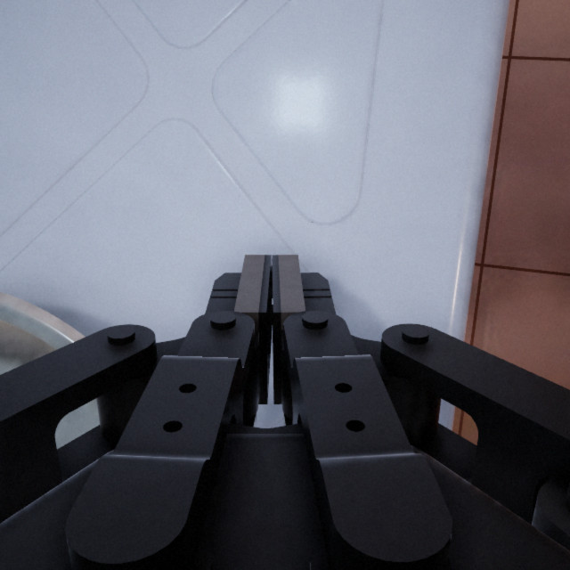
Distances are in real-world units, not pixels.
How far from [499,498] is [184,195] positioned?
0.416 ft

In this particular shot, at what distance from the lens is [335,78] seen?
17.5cm

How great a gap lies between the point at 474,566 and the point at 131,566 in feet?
0.119

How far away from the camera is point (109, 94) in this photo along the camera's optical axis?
0.630ft

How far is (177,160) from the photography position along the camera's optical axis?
18.8cm

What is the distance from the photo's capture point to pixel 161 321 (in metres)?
0.192

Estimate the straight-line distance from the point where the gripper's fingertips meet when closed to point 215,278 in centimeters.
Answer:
3.6

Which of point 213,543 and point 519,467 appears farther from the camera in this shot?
point 519,467

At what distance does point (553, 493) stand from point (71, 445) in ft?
0.270

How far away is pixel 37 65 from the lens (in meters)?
0.197

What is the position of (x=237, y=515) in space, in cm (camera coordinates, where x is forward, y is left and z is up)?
(7.3, 0.6, -2.7)

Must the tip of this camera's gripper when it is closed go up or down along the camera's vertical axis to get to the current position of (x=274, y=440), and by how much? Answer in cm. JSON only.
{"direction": "down", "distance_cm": 1.8}

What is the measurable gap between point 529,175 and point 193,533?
908 mm

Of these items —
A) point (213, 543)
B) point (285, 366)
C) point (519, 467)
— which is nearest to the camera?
point (213, 543)

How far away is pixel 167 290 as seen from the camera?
7.52 inches

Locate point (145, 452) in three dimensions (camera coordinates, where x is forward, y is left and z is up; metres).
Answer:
(0.074, 0.017, -0.020)

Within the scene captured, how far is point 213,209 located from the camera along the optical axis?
18.6 cm

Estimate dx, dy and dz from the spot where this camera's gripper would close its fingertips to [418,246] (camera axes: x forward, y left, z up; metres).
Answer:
(0.017, -0.041, 0.015)

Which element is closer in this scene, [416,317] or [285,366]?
[285,366]

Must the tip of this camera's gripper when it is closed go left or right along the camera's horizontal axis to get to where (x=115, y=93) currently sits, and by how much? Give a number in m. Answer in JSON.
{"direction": "left", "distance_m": 0.050}

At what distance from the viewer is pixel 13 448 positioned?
0.091 metres

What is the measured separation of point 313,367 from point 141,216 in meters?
0.116

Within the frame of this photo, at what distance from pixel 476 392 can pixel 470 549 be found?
0.103 ft

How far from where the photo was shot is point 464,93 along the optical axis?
0.550ft

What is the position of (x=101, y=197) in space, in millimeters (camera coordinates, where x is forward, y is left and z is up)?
(195, 58, 28)

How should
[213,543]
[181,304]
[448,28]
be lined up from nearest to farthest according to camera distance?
[213,543], [448,28], [181,304]
